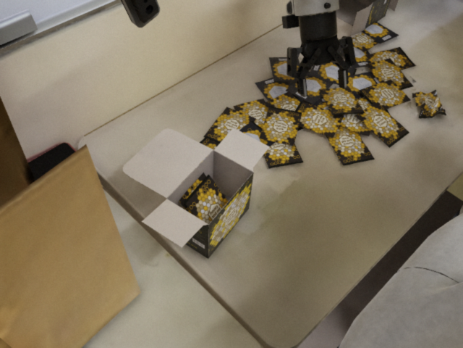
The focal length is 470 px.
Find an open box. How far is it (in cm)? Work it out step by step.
Position in the image: (160, 154)
Opposite edges: (139, 151), (248, 209)
Apparent size = sqrt((248 - 139)**2 + (209 - 151)**2) = 123 px
Physical size ~ 22.7 cm
Distance = focal length * physical size / apparent size = 470 * 22.7 / 123 = 86.7 cm
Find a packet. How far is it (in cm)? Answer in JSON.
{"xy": [346, 101], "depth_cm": 108.9}
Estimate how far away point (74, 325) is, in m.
0.662
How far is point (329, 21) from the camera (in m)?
0.929
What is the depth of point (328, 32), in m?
0.935
